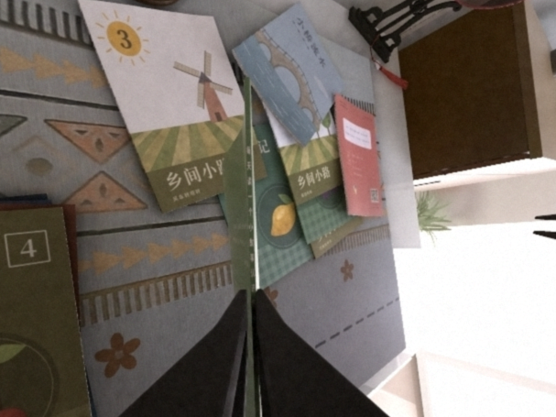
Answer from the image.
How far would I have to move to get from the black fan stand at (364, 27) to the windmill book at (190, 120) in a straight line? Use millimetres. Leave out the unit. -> 519
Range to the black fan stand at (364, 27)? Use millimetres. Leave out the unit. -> 662
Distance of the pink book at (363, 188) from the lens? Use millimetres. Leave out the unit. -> 589
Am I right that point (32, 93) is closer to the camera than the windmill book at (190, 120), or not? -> yes
